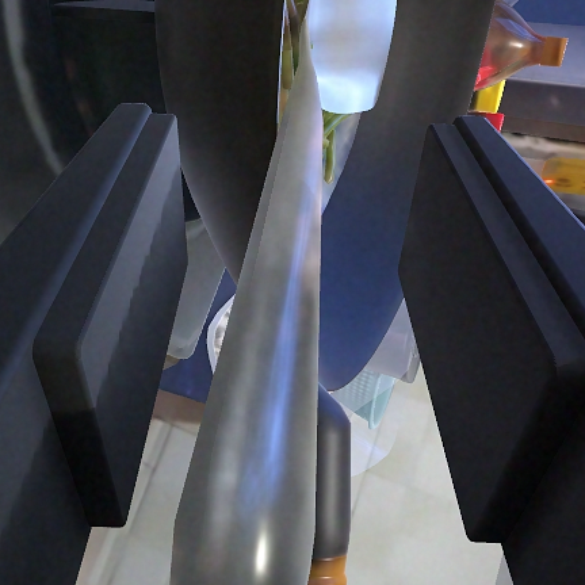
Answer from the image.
How far is pixel (337, 279) in front of your fingers, counting only the gripper's forward direction? Use a full sentence.
Projected onto the approach axis, the distance from the fingertips to pixel (337, 279) comes to 22.2 centimetres.
Does pixel (141, 41) appear on the left or right relative to the tool tip? Use a full sentence.
For alignment with pixel (141, 41), the direction of travel is left.
How far are the gripper fingertips from pixel (386, 164)? Tell me briefly.
The distance from the fingertips to pixel (386, 164) is 36.1 centimetres.
Find the distance between pixel (141, 41) and the camera. Tell me briefly.
In camera coordinates, pixel (141, 41) has a depth of 27.4 centimetres.
In this wrist-cam shot, is pixel (337, 279) on the left or the right side of the fingers? Tell me briefly.
To reach pixel (337, 279), the hand has to go right.
